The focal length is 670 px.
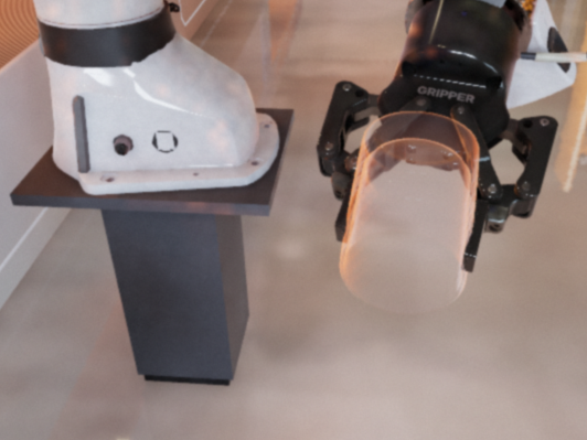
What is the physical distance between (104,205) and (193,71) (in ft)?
0.477

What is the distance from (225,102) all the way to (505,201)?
31.2 cm

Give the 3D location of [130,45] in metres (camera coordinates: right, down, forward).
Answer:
(-0.138, -0.148, 0.583)

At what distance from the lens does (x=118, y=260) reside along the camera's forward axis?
705 mm

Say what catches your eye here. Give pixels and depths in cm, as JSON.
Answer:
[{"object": "clear glass", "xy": [382, 237], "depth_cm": 35.8}]

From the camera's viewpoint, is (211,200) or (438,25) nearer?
(438,25)

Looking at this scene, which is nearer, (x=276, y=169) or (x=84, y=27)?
(x=84, y=27)

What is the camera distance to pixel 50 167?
660mm

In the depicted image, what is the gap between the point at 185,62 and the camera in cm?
61.5

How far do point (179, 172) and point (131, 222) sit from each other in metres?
0.087

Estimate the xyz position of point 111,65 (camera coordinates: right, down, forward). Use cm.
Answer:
(-15.5, -13.2, 58.6)

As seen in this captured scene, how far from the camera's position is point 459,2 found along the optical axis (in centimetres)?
42.7

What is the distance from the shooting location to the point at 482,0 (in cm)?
42.6

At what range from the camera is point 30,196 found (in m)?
0.618

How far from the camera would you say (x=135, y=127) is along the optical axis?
609 mm

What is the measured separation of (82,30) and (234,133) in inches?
6.03

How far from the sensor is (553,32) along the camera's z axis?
465 millimetres

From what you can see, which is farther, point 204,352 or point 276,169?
point 204,352
